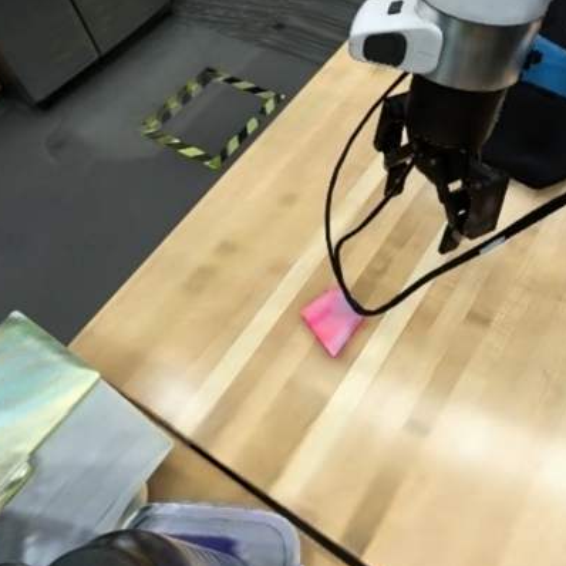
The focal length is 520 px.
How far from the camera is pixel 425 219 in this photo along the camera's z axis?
2.135 ft

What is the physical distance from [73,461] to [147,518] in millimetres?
110

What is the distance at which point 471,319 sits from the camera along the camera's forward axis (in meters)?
0.57

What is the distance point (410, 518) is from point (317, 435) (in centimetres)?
11.9

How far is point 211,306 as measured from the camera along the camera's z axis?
0.64 meters

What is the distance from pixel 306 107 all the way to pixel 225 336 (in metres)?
0.39

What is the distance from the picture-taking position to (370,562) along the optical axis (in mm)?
467

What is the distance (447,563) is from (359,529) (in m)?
0.08

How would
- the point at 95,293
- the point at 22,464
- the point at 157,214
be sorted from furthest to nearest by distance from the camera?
the point at 157,214
the point at 95,293
the point at 22,464

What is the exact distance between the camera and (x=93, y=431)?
1.275ft

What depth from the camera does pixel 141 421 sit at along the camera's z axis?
1.420 ft

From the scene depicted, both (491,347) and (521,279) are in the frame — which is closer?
(491,347)

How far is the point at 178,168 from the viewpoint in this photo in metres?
2.23

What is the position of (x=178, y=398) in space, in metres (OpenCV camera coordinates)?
(-0.114, 0.128, 0.583)

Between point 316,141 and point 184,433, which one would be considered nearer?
point 184,433

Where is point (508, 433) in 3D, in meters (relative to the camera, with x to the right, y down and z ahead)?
(0.225, 0.150, 0.502)

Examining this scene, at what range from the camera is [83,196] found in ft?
7.29
